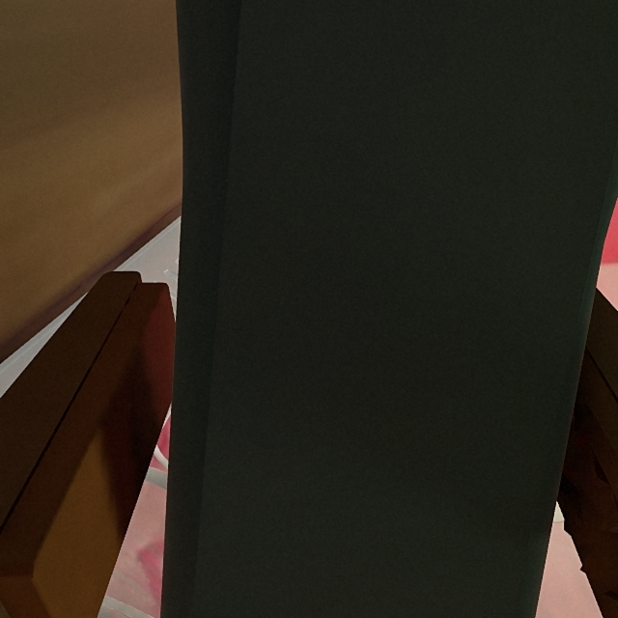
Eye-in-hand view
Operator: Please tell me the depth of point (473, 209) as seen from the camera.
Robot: About 3.3cm from the camera.
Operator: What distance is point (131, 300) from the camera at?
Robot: Its depth is about 6.0cm.
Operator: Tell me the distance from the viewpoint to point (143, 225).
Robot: Looks like 20.9cm.
